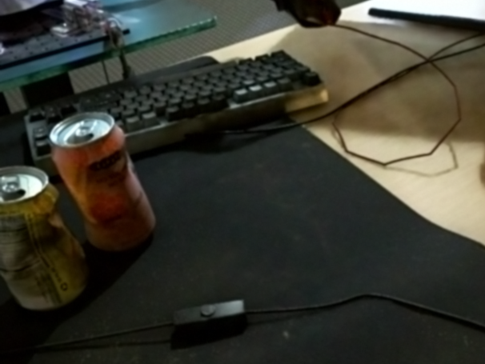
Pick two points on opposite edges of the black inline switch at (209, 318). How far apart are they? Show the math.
Real size ~ 2.2 cm
Endpoints: (207, 304), (212, 331)
Apparent size = sqrt((212 - 207)**2 + (331 - 304)**2) = 27 px
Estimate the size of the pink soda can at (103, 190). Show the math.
Real size ~ 13.1 cm
Endpoints: (76, 115), (126, 251)
Apparent size = sqrt((126 - 76)**2 + (251 - 115)**2) = 145 px
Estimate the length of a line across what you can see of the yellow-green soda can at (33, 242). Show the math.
Real size ~ 12.4 cm
Endpoints: (2, 168), (61, 307)
Apparent size = sqrt((61 - 2)**2 + (307 - 168)**2) = 151 px
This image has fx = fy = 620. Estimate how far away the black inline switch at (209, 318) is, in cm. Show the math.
Distance from the camera = focal length * real size / apparent size = 620 * 2.2 / 27 = 50.5 cm
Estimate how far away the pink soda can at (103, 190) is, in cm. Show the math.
Distance from the camera = focal length * real size / apparent size = 620 * 13.1 / 145 = 56.0 cm
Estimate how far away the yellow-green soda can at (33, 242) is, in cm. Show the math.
Distance from the camera = focal length * real size / apparent size = 620 * 12.4 / 151 = 50.9 cm
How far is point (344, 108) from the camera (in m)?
0.790
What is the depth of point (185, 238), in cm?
60.0
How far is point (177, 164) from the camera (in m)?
0.704
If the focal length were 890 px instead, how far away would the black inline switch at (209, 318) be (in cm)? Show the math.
Distance from the camera = focal length * real size / apparent size = 890 * 2.2 / 27 = 72.5 cm
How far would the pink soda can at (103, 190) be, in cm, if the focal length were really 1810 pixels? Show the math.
Distance from the camera = focal length * real size / apparent size = 1810 * 13.1 / 145 = 163.5 cm
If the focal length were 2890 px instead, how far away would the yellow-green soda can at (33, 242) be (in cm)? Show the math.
Distance from the camera = focal length * real size / apparent size = 2890 * 12.4 / 151 = 237.3 cm
